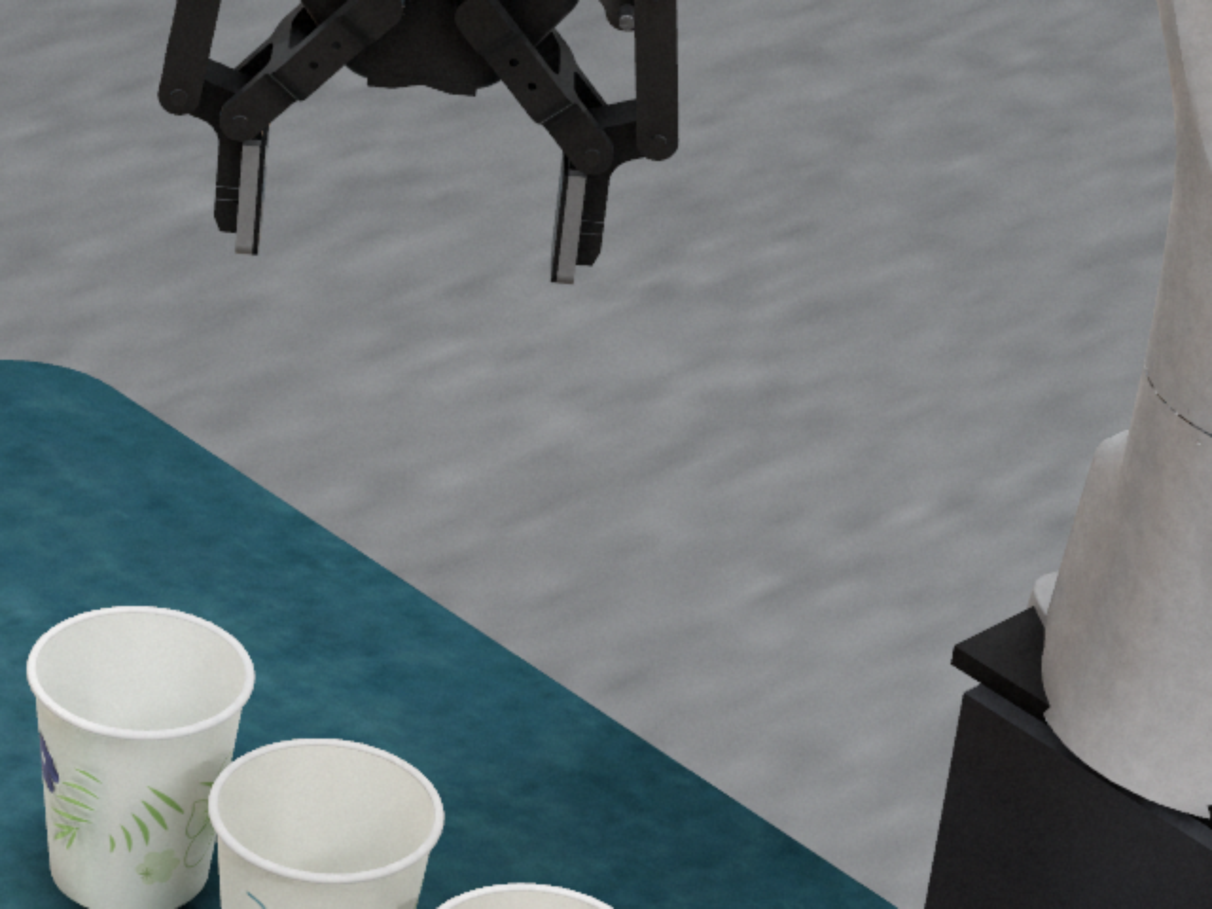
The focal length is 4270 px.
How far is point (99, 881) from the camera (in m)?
1.390
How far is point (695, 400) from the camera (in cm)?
313.5
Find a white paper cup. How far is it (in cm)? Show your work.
Position in the image: (146, 786)
Edges: (41, 757), (230, 757)
Span in the image = 230 - 41 = 189 px
Physical span ≈ 6.1 cm
Distance from the camera = focal length · physical span / span in the image = 4270 · 6.1 / 189 = 137.8 cm
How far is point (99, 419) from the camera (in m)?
1.660
